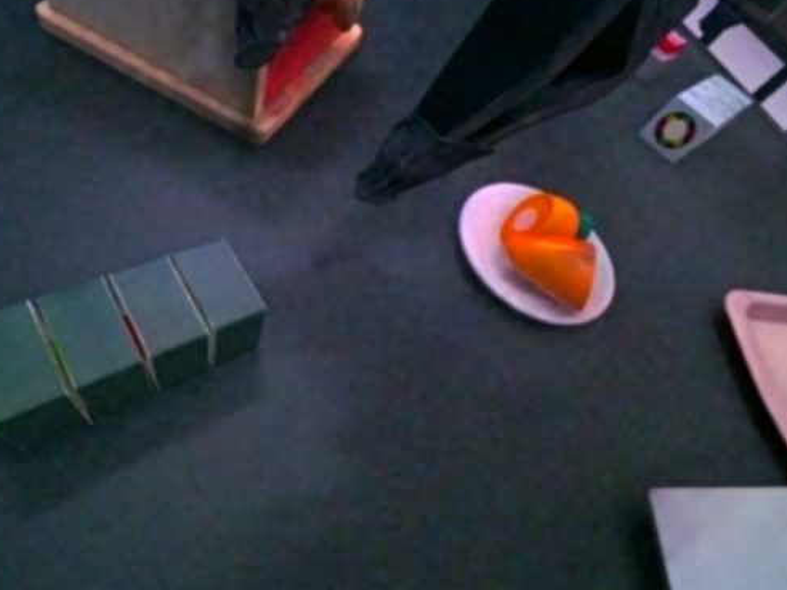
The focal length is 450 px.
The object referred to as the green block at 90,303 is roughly 0.050 m long.
